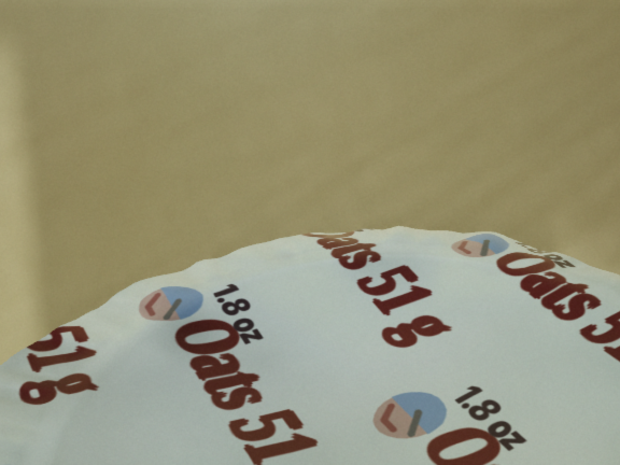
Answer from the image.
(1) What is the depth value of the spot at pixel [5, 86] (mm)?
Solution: Around 241 mm.
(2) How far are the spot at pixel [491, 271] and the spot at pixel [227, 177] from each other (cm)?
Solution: Around 11.0 cm.
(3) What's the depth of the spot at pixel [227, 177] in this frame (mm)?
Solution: Around 231 mm.
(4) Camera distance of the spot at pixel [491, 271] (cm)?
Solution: Around 13.4 cm.
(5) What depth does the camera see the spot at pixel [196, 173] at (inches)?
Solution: Around 9.1 in.
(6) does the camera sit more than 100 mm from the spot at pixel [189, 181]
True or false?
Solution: True.
